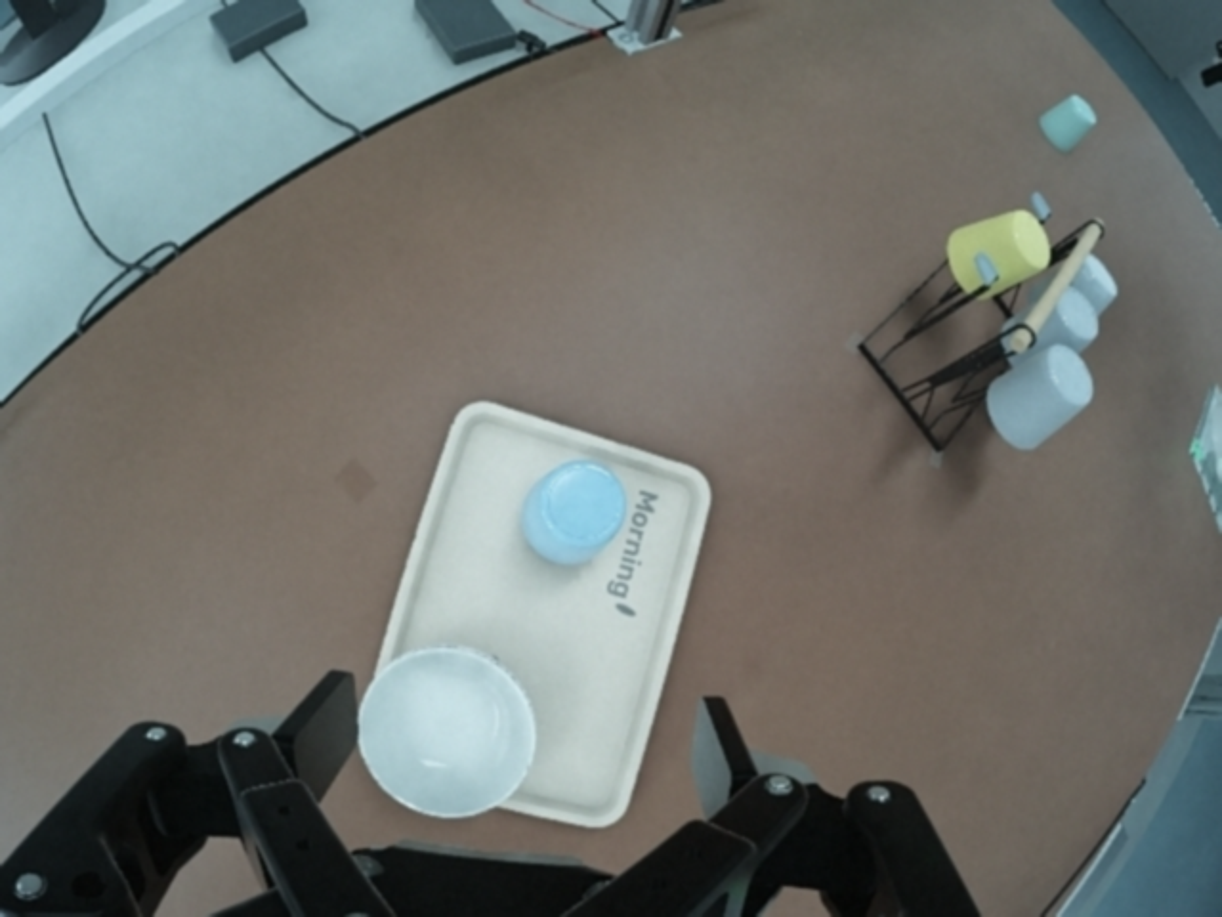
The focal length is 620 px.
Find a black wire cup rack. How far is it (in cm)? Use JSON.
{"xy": [1039, 312], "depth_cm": 39.8}
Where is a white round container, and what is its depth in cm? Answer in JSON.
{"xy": [459, 700], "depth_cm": 42.0}
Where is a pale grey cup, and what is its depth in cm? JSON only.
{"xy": [1020, 417], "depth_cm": 45.0}
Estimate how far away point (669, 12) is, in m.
0.560
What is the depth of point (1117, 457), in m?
0.627
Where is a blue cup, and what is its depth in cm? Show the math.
Position in the image: (558, 524)
Opposite edges: (540, 477), (607, 544)
Size in pixels = √((607 − 540)² + (544 − 477)²) = 95 px
Physical size ≈ 6.3 cm
Distance = focal length × physical size ÷ size in pixels = 620 × 6.3 ÷ 95 = 41.1 cm
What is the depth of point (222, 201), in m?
0.486
